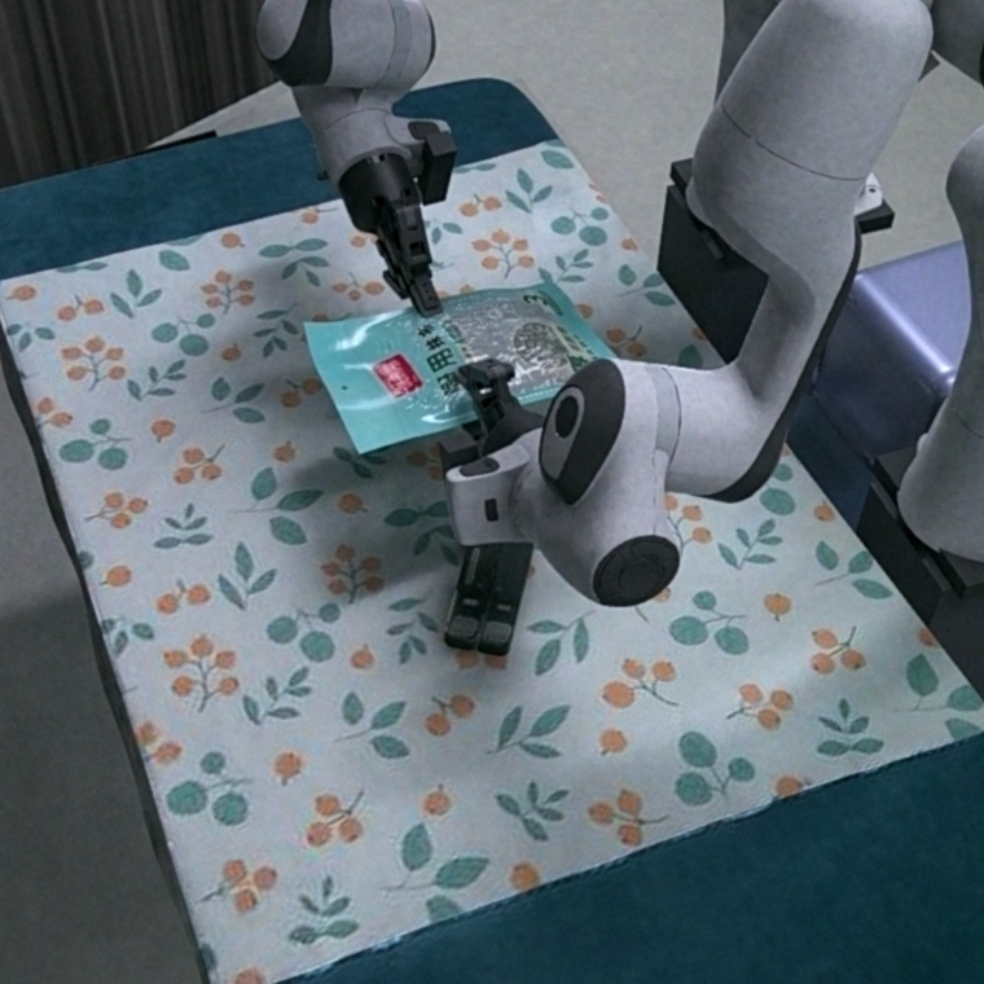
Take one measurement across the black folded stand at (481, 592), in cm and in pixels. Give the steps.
True size: about 6.3 cm
Edges: (455, 586), (521, 602)
Apparent size = sqrt((521 - 455)^2 + (602 - 586)^2) = 68 px
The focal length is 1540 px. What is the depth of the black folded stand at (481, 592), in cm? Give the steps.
Distance from the camera = focal length * true size / apparent size = 1540 * 6.3 / 68 = 142.7 cm
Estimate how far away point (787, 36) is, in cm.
93.9
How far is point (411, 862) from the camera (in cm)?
125.1
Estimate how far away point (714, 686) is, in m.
1.357
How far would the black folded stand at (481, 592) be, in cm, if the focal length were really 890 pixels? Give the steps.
Distance from the camera = focal length * true size / apparent size = 890 * 6.3 / 68 = 82.5 cm
